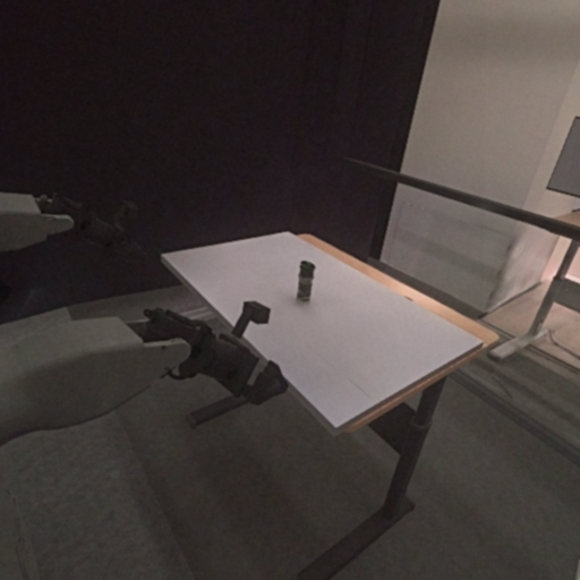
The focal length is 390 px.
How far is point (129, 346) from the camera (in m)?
0.447
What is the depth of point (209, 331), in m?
0.551
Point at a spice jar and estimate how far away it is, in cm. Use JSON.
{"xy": [306, 271], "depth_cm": 98.4}
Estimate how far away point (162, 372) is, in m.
0.483
